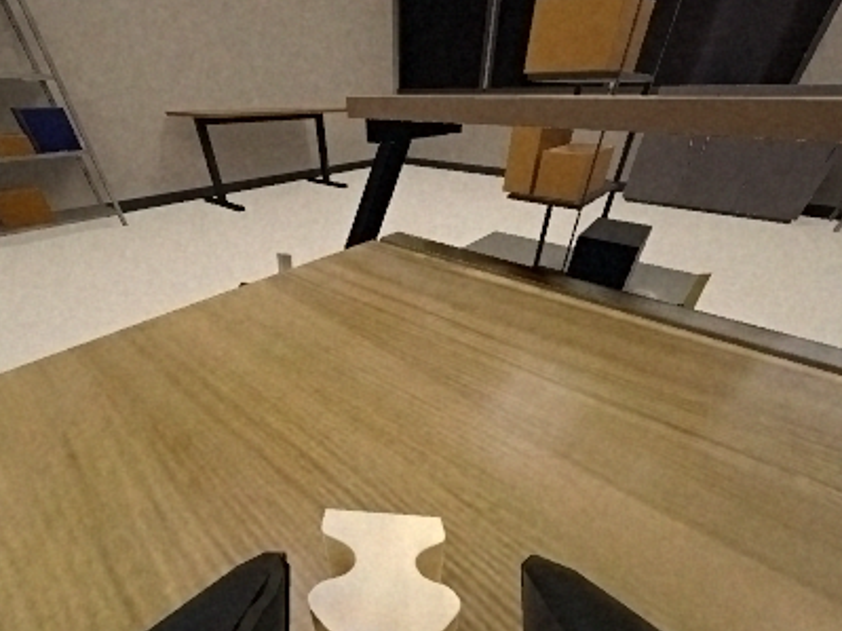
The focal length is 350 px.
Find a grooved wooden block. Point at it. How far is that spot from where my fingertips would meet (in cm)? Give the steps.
Where the fingertips would meet: at (404, 604), depth ≈ 8.0 cm
Grooved wooden block: at (359, 623), depth ≈ 7.2 cm
Forward = object depth - fingertip depth = 7.2 - 8.0 = -0.8 cm
Right of the fingertips ≈ -0.9 cm
Down from the fingertips ≈ -0.2 cm
Straight-line distance = √(forward² + right² + down²) = √((-0.8)² + (-0.9)² + (-0.2)²) = 1.2 cm
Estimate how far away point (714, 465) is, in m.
0.16
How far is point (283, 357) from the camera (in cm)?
23.0
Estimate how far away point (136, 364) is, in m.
0.23
